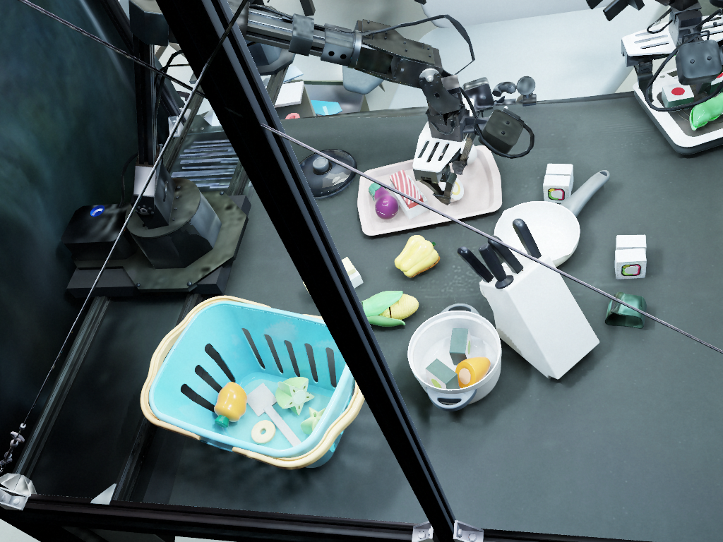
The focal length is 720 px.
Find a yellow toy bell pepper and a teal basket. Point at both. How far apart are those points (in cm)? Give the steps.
Yellow toy bell pepper: pixel (412, 261), depth ≈ 102.7 cm
Teal basket: pixel (221, 330), depth ≈ 96.6 cm
Difference across the image ≈ 27.7 cm
Depth difference = 102.7 − 96.6 = 6.1 cm
Distance = √(difference across the image² + depth difference²) = √(27.7² + 6.1²) = 28.4 cm
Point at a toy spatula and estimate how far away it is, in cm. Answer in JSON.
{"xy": [265, 404], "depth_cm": 97.8}
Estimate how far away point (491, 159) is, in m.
1.15
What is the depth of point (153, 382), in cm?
89.0
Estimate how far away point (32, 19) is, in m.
1.07
